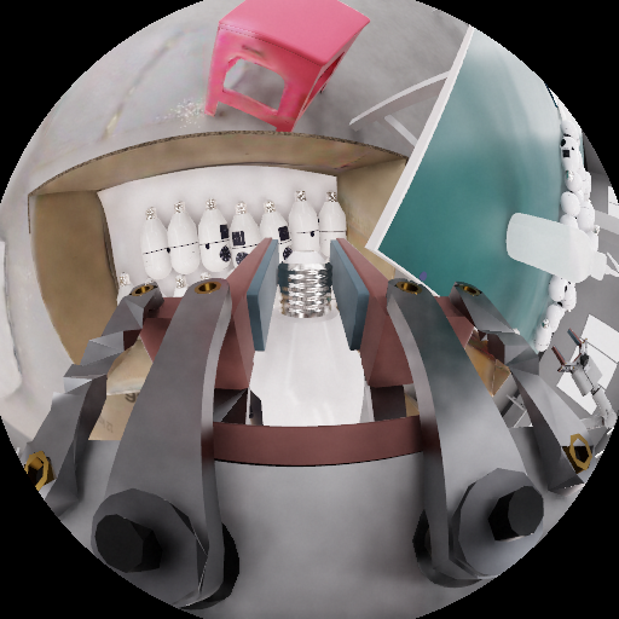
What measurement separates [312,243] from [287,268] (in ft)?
1.316

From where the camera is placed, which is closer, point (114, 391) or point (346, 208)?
point (114, 391)

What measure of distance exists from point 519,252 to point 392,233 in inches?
9.09

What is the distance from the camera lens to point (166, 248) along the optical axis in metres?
0.389

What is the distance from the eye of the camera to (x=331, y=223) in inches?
18.40

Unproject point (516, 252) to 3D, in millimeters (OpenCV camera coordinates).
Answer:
(293, -81, 215)

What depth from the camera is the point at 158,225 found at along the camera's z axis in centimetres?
36.6

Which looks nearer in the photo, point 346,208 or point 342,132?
point 346,208

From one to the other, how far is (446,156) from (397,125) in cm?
67.4

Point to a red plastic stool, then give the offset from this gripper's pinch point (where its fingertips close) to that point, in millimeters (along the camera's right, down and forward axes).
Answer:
(312, 61), offset (8, -450, 131)

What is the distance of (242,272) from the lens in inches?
2.54

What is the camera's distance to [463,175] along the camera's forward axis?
0.165 metres

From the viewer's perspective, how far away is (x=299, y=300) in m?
0.093

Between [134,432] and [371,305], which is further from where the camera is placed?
[371,305]

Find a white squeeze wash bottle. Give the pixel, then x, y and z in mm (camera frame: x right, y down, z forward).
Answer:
(547, 238), at (300, -89, 159)

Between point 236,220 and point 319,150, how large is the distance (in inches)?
8.51

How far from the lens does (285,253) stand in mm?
466

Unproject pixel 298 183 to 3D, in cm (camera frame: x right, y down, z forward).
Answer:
(-2.6, -28.7, 45.7)

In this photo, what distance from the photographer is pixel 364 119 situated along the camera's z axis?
0.595 metres
